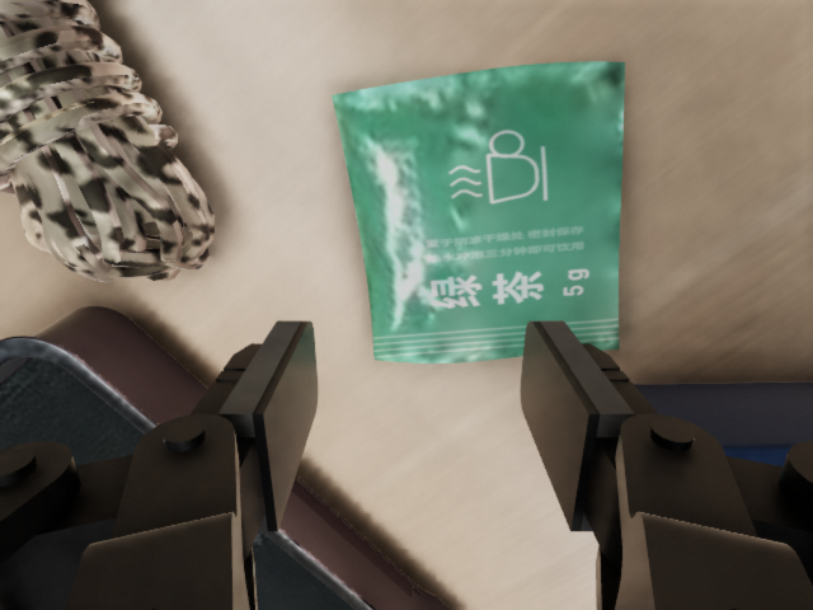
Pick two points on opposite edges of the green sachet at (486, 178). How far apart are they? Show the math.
Physical span: about 9.7 cm
Endpoints: (477, 71), (503, 358)
Span in the image = sqrt((503 - 477)^2 + (358 - 71)^2) = 288 px
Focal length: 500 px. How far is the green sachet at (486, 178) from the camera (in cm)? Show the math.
Depth = focal length * physical span / span in the image = 500 * 9.7 / 288 = 16.8 cm
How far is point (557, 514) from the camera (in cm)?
22.2
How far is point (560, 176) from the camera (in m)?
0.160
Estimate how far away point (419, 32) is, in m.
0.150
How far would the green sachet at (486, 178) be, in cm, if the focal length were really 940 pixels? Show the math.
Depth = focal length * physical span / span in the image = 940 * 9.7 / 288 = 31.7 cm
